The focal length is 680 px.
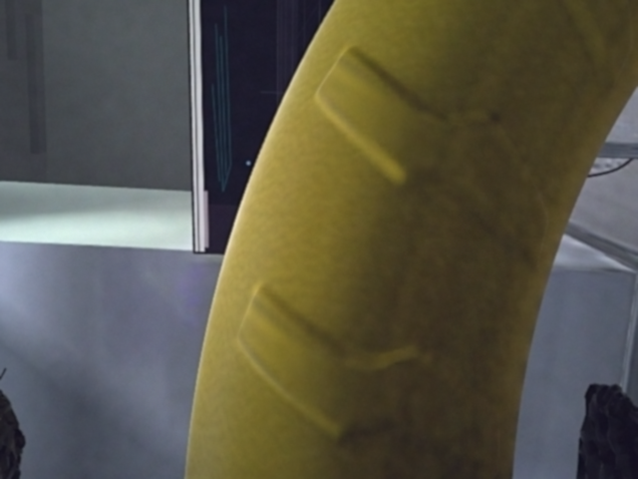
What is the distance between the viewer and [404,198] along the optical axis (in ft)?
0.229

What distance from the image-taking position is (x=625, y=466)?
85 mm

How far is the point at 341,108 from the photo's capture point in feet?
0.240

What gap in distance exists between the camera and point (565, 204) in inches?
3.11

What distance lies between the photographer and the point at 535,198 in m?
0.073

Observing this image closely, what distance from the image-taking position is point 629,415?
0.087 m

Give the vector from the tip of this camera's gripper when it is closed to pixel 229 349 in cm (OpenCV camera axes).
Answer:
(-0.7, -1.4, -2.4)

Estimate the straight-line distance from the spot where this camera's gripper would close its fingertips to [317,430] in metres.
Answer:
0.032

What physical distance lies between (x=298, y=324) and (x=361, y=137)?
0.068ft

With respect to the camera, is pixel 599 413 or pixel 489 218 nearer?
pixel 489 218

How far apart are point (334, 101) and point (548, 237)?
0.029 m

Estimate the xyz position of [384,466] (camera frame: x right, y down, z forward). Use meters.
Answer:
(0.006, 0.022, 0.067)

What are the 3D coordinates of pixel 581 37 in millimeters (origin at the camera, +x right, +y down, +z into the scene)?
(29, -22, 74)

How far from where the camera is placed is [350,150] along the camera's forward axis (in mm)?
72

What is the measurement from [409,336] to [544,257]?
0.068 feet

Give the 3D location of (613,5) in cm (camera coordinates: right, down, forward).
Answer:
(3.2, -2.6, 7.4)

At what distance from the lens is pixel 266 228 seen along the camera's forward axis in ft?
0.248

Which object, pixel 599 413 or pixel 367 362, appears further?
pixel 599 413

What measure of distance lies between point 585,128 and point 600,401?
3.8cm

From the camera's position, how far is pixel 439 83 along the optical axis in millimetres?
72

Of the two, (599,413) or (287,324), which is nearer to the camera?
(287,324)
